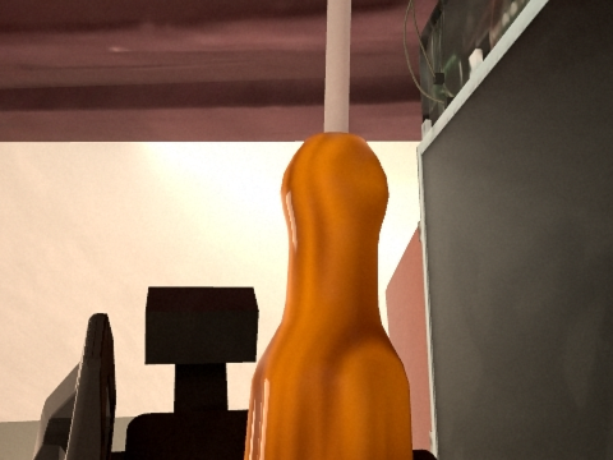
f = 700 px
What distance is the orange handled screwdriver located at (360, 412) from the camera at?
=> about 92 mm
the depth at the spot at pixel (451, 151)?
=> about 405 mm
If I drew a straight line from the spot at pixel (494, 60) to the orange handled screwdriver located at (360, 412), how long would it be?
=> about 274 mm
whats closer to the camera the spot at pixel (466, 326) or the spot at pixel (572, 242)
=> the spot at pixel (572, 242)
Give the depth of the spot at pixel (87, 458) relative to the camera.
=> about 147 mm
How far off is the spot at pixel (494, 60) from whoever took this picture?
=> about 331 mm
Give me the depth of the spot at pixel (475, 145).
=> about 361 mm
